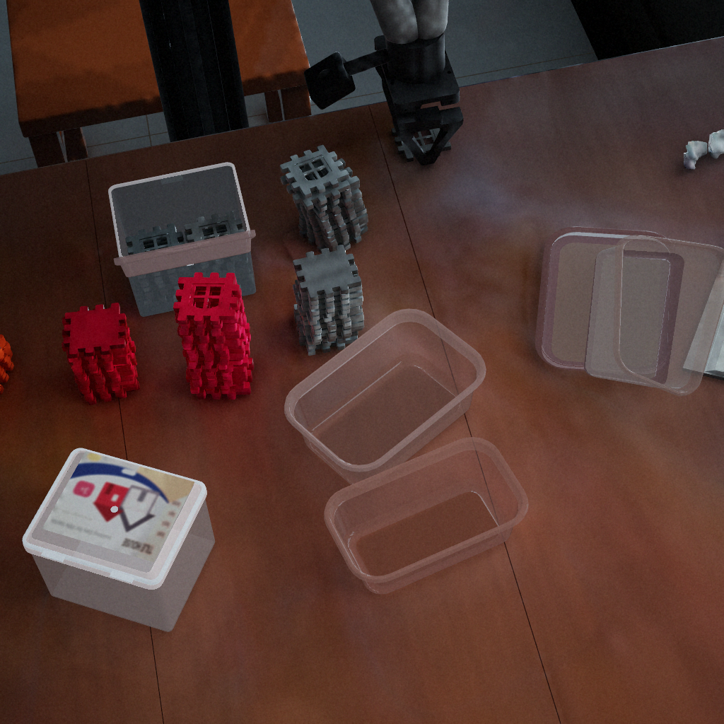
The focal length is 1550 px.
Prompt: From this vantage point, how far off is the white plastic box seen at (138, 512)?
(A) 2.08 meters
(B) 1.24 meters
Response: (B) 1.24 meters

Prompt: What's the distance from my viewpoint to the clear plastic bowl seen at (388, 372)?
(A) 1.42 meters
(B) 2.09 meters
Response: (A) 1.42 meters

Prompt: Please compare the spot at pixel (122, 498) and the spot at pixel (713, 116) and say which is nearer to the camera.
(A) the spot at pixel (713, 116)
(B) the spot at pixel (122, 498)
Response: (B) the spot at pixel (122, 498)

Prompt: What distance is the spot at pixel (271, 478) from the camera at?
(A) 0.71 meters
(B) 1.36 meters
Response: (B) 1.36 meters

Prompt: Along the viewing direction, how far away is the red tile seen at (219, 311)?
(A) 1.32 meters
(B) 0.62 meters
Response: (A) 1.32 meters

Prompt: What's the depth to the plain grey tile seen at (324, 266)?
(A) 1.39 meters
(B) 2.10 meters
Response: (A) 1.39 meters

